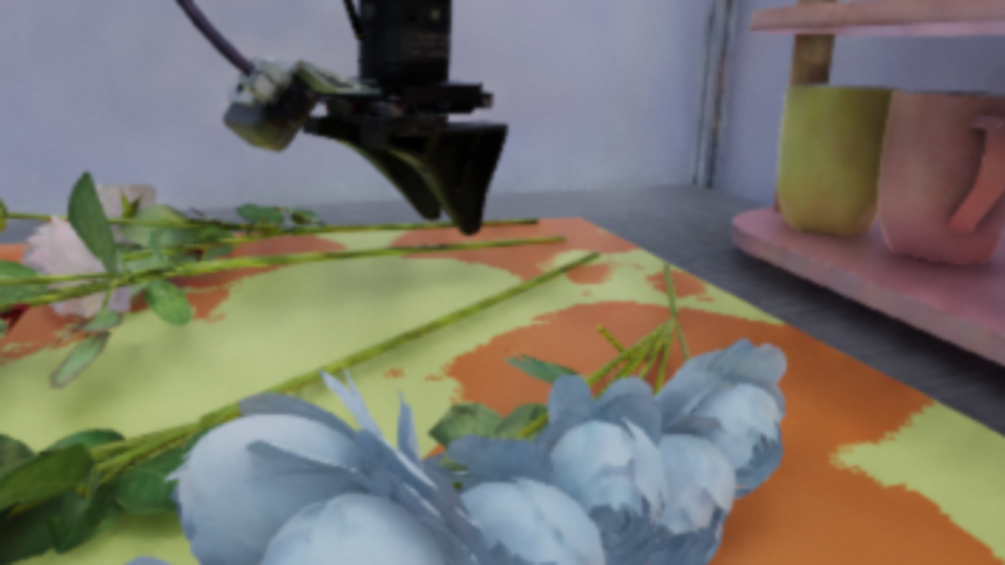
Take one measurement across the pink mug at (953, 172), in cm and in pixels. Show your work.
Actual span ≈ 11.2 cm
Edges: (937, 263), (968, 91)
Apparent span = √((968 − 937)² + (263 − 91)²) = 175 px
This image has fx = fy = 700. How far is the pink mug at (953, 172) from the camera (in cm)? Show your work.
Depth = focal length × actual span ÷ apparent span = 700 × 11.2 ÷ 175 = 44.8 cm
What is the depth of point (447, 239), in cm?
60.6
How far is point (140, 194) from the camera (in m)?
0.488
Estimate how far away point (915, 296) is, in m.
0.401
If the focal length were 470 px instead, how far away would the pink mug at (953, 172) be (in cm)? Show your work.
Depth = focal length × actual span ÷ apparent span = 470 × 11.2 ÷ 175 = 30.1 cm
